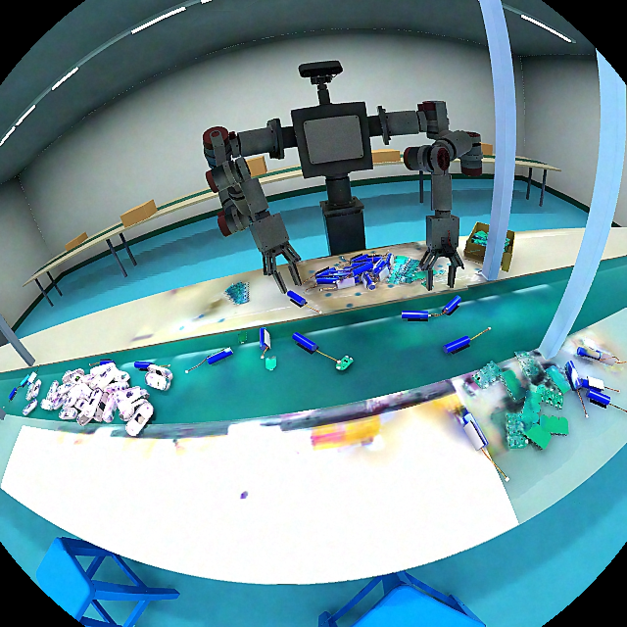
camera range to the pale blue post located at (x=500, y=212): 556 mm
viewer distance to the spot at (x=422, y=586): 461 mm
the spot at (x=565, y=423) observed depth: 319 mm
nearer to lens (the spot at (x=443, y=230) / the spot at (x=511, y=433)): the spot at (x=511, y=433)
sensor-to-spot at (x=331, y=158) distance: 879 mm
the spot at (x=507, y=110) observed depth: 380 mm
